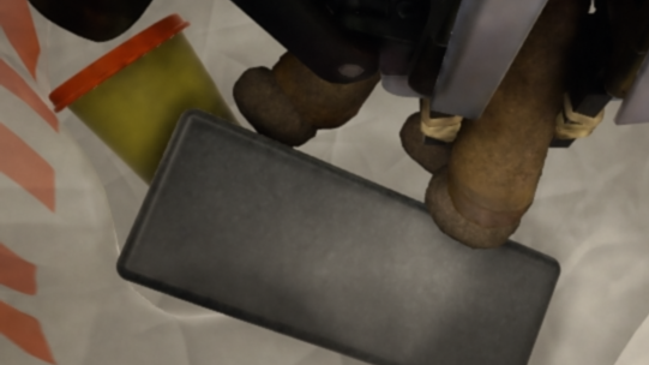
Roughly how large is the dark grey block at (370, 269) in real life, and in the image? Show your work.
True size ≈ 12.2 cm
Edge pixels: (148, 189), (539, 330)
Apparent size = √((539 − 148)² + (330 − 189)²) = 416 px
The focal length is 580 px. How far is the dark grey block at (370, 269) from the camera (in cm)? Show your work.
Depth = focal length × true size ÷ apparent size = 580 × 12.2 ÷ 416 = 17.0 cm
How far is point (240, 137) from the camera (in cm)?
15.9
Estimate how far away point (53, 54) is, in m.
0.237
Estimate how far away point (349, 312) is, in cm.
16.6
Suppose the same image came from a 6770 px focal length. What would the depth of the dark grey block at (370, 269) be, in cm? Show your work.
Depth = focal length × true size ÷ apparent size = 6770 × 12.2 ÷ 416 = 198.5 cm
